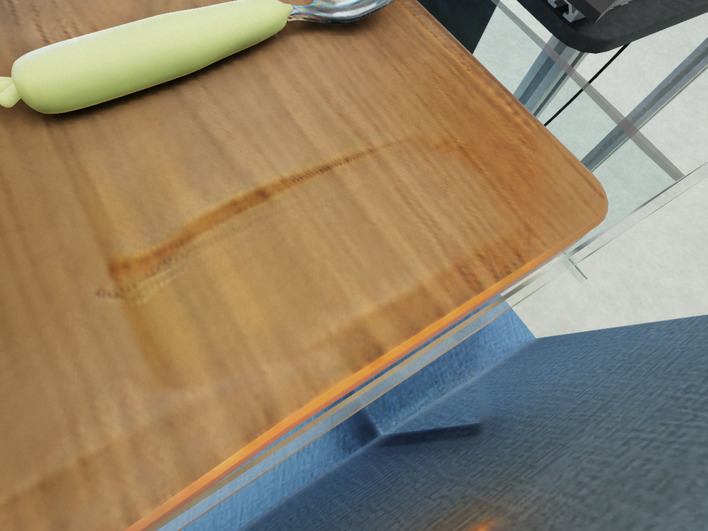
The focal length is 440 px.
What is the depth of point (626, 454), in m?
0.148
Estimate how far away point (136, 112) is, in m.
0.143
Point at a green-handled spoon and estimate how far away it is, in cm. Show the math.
Position in the image: (104, 79)
Opposite edges: (191, 9), (208, 65)
Span in the image = √((208 − 191)² + (65 − 9)²) = 59 px
Actual span ≈ 1.8 cm
Distance = focal length × actual span / span in the image = 440 × 1.8 / 59 = 13.4 cm
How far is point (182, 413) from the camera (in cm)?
10.5
